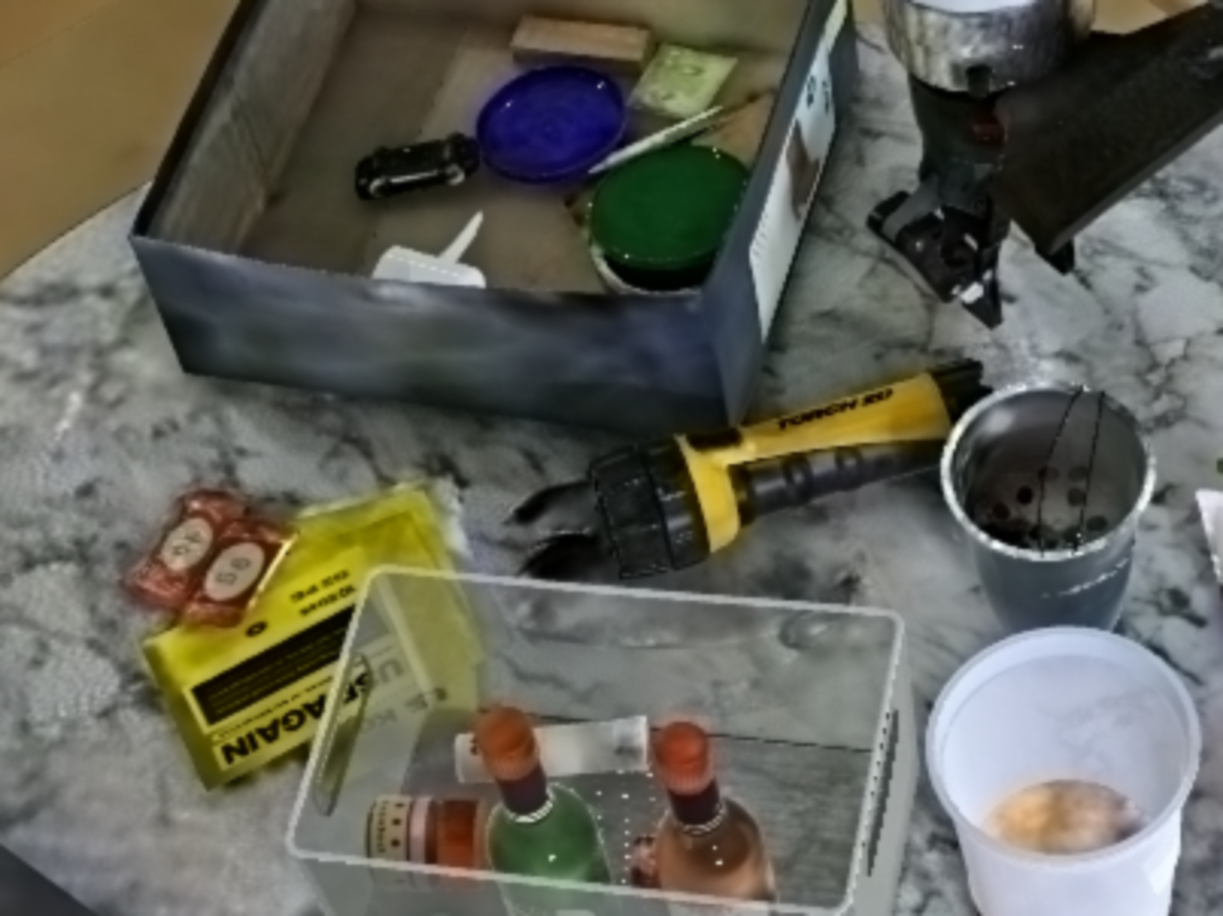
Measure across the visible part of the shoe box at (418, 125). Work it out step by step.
True size ≈ 33.5 cm
Edge pixels: (194, 95), (821, 181)
Apparent size = √((821 − 194)² + (181 − 95)²) = 633 px
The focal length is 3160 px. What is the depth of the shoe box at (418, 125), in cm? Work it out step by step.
Depth = focal length × true size / apparent size = 3160 × 33.5 / 633 = 167.2 cm
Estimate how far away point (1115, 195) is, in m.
1.262
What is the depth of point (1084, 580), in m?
1.453
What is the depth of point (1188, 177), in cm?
169.4
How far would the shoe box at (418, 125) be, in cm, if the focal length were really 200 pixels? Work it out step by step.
Depth = focal length × true size / apparent size = 200 × 33.5 / 633 = 10.6 cm
